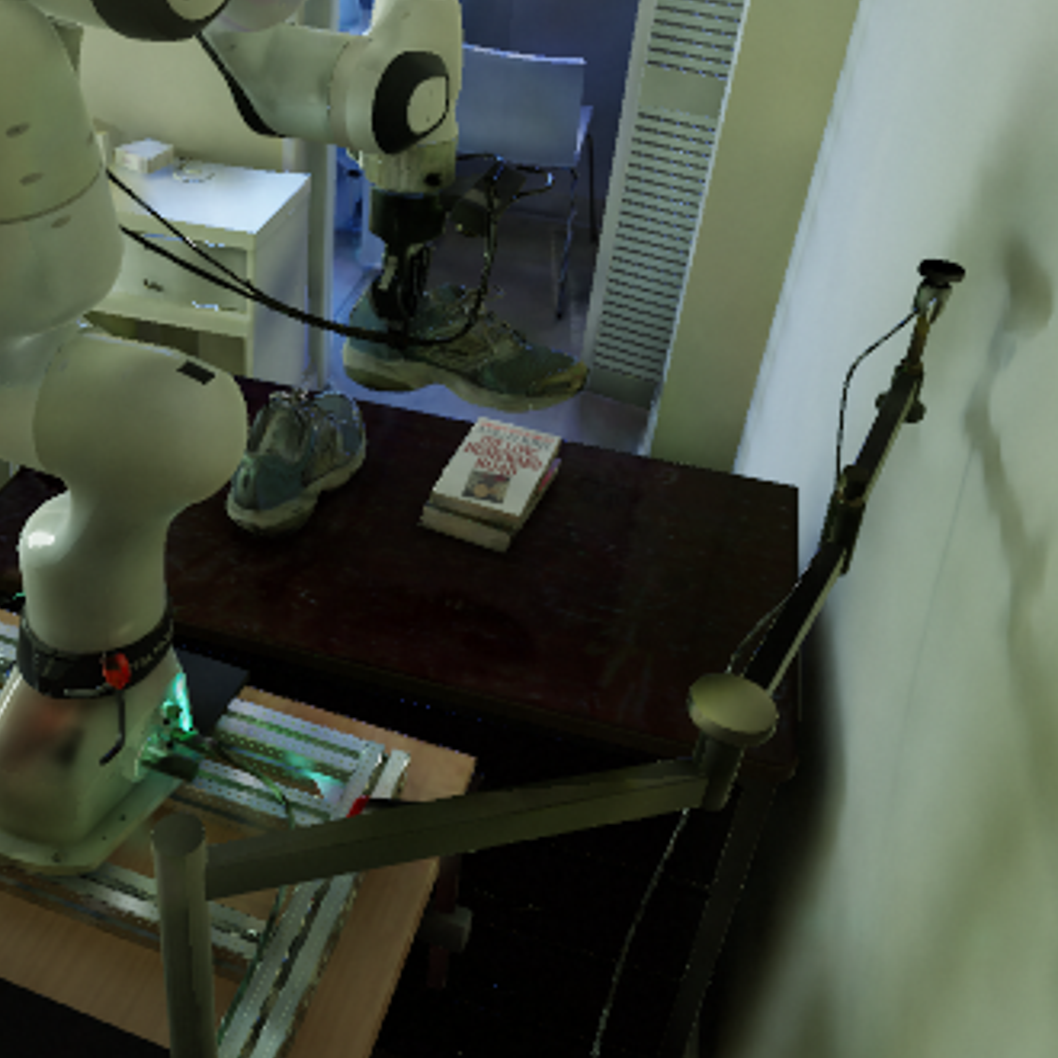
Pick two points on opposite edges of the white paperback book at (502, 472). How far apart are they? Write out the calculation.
Physical span ≈ 10.9 cm
Edges: (453, 458), (541, 483)
Span in pixels = √((541 - 453)² + (483 - 458)²) = 91 px
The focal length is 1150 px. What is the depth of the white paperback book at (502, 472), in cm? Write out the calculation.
Depth = focal length × physical span / span in pixels = 1150 × 10.9 / 91 = 137.7 cm
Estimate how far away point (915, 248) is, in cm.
121.6
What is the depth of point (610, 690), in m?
1.119
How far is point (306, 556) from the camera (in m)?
1.268
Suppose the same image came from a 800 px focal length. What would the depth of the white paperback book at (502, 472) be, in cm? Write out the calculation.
Depth = focal length × physical span / span in pixels = 800 × 10.9 / 91 = 95.8 cm
